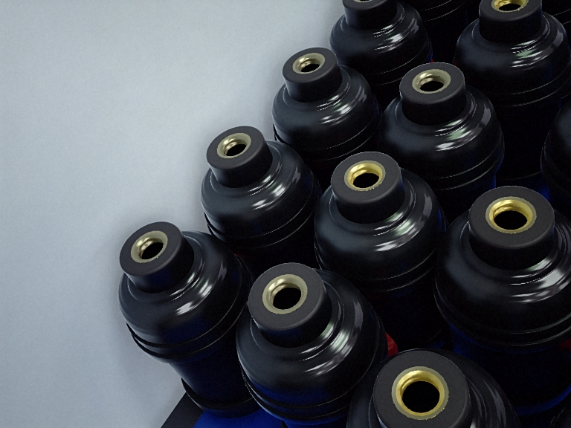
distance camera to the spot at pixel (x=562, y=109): 178 millimeters
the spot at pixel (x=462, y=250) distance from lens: 153 millimeters
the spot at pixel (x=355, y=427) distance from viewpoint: 134 millimeters
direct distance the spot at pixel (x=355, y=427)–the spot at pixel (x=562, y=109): 112 millimeters
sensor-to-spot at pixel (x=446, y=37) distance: 259 millimeters
